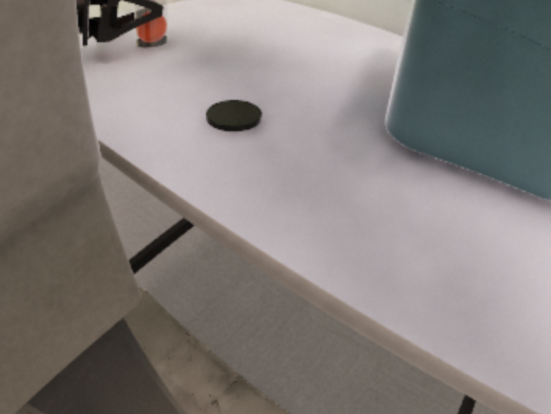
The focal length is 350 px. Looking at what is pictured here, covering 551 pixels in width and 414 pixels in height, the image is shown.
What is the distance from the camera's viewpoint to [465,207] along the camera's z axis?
0.235m

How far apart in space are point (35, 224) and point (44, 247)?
0.053ft

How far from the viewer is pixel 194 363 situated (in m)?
0.602

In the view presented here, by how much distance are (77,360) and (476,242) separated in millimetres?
309

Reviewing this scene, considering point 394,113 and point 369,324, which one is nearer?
point 369,324

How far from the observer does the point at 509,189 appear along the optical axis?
0.260 m

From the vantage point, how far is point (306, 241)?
198 millimetres

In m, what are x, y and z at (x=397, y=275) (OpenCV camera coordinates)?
(0.067, 0.038, 0.184)

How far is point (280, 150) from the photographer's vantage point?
26.2cm

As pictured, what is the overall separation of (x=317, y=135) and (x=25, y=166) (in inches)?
8.61

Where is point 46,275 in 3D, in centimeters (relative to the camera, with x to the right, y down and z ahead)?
(-12.0, 3.3, 15.4)

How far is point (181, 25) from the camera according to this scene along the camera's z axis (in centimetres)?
50.7

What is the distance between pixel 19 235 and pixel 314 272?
149 mm

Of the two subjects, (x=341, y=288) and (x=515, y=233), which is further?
(x=515, y=233)

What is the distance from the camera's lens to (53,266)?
0.157 meters

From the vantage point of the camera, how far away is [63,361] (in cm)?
18.7

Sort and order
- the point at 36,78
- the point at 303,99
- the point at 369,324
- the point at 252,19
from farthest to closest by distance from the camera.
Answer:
the point at 252,19
the point at 303,99
the point at 369,324
the point at 36,78
